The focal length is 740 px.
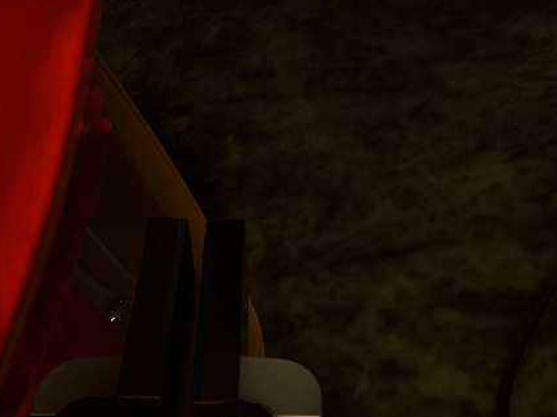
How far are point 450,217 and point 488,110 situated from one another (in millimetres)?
75

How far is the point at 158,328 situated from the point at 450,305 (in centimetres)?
27.4

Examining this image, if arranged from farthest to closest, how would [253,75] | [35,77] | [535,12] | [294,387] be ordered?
[253,75] → [535,12] → [35,77] → [294,387]

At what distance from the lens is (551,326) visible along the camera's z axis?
1.118 ft

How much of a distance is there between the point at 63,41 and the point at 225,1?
1.461ft

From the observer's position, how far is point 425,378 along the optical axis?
0.348 m

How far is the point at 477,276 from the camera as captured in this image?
0.369 metres

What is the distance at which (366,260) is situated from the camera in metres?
0.397

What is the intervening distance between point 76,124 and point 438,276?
0.258m

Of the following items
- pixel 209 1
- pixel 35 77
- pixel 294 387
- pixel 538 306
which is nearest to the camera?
pixel 294 387

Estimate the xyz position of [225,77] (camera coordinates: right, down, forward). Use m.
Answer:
(-0.038, -0.093, 0.531)

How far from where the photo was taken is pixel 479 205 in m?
0.392

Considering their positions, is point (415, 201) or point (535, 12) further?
point (535, 12)

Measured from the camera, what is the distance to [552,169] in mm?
389

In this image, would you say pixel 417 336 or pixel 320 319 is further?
pixel 320 319

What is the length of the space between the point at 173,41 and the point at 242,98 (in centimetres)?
10.5

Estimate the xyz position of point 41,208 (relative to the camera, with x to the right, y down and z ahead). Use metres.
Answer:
(-0.045, 0.000, 0.142)

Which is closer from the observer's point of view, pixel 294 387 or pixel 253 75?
pixel 294 387

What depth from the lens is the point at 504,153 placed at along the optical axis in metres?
0.406

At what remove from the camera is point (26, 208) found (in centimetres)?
14.0

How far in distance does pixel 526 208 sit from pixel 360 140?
11.1 centimetres

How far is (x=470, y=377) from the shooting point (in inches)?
13.40

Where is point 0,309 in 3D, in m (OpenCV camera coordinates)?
(-0.049, 0.018, 0.132)
